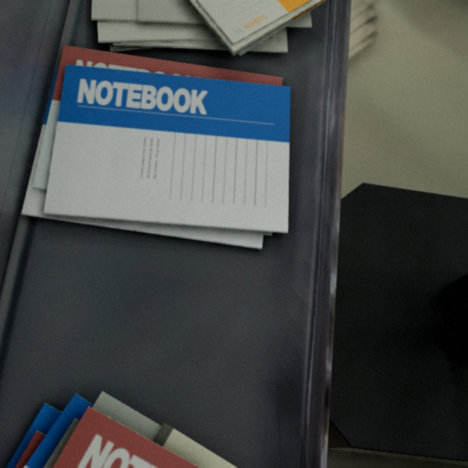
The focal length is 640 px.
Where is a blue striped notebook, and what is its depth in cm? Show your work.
Pixel: (214, 132)
Edge pixels: (54, 139), (289, 158)
Size in pixels = sqrt((289 - 54)**2 + (158 - 139)**2) = 236 px
Real size ~ 24.7 cm
Depth = focal length * real size / size in pixels = 640 * 24.7 / 236 = 67.0 cm
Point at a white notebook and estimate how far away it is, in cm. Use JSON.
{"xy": [280, 21], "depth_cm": 71.6}
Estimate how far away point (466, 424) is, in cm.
137.0
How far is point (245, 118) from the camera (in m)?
0.697
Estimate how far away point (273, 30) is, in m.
0.720
